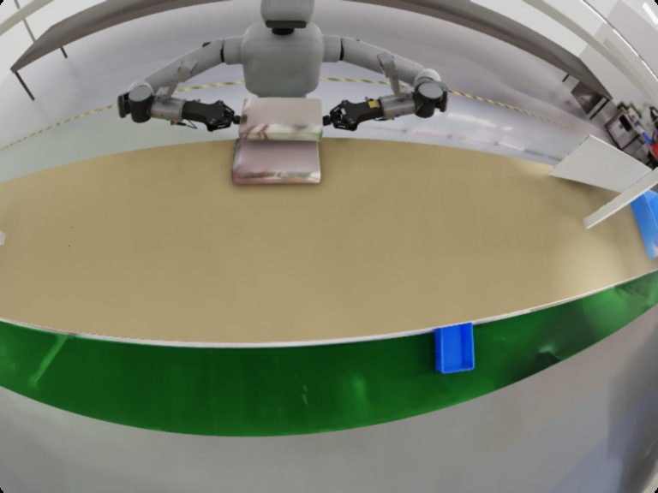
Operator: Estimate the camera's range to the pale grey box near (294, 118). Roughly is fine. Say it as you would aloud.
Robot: fifty-nine centimetres
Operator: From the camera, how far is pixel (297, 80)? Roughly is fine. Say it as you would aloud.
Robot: eighty-one centimetres
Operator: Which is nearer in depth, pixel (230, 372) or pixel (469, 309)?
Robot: pixel (469, 309)
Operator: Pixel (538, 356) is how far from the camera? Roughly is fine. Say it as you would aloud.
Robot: ninety-three centimetres
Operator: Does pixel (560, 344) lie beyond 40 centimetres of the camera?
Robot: yep
